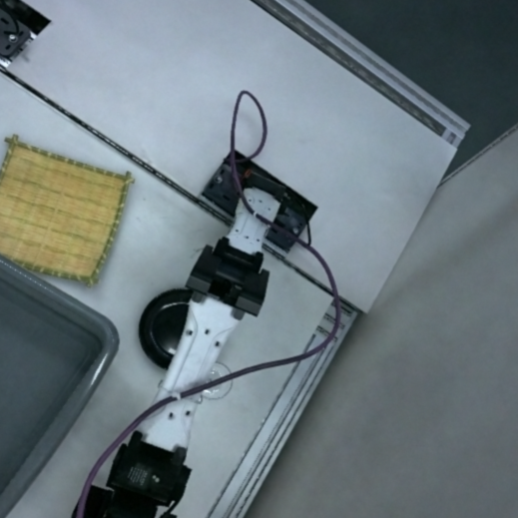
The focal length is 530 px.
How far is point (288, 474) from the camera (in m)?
0.899
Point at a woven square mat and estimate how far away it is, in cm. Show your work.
Location: (41, 209)
Edges: (33, 271), (70, 158)
Size in the image = √((70 − 33)² + (271 − 158)²) = 119 px
Actual size ≈ 21.5 cm
Depth = focal length × actual size / size in the image = 530 × 21.5 / 119 = 95.8 cm
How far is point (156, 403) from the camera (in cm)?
59.8
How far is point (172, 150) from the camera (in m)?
1.019
